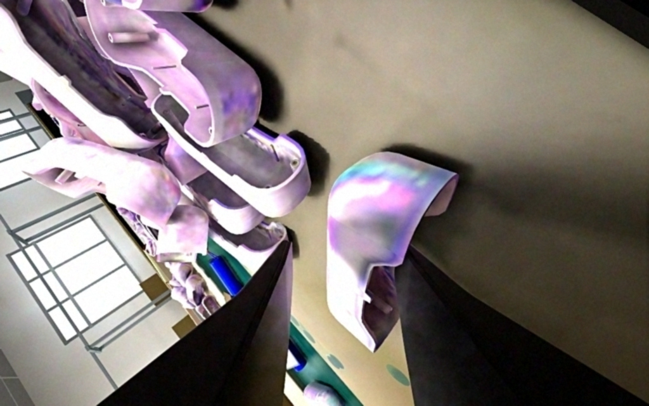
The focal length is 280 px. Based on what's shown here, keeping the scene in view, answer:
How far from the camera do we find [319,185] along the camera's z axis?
0.129 meters

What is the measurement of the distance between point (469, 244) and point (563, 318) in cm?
3.1

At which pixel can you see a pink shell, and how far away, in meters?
(364,196), 0.073 meters

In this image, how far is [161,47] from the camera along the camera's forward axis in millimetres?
144

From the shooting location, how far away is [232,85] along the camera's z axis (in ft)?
0.324

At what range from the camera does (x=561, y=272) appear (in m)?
0.074

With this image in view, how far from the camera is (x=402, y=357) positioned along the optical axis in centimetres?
16.4

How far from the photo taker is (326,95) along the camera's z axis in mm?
98

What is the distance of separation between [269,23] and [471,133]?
3.01 inches

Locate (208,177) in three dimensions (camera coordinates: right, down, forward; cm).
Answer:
(-8.8, -1.9, 21.5)

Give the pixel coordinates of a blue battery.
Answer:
(234, 289)

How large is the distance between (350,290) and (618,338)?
2.86 inches

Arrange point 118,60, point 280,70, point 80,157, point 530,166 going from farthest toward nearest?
point 80,157 > point 118,60 > point 280,70 > point 530,166

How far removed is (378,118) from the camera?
0.290ft

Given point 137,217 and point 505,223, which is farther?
point 137,217

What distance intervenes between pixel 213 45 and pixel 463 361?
12.6 centimetres

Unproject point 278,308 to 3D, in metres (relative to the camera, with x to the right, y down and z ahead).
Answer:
(-0.010, 0.023, 0.061)

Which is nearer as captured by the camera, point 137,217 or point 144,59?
point 144,59

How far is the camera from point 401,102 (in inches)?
3.15
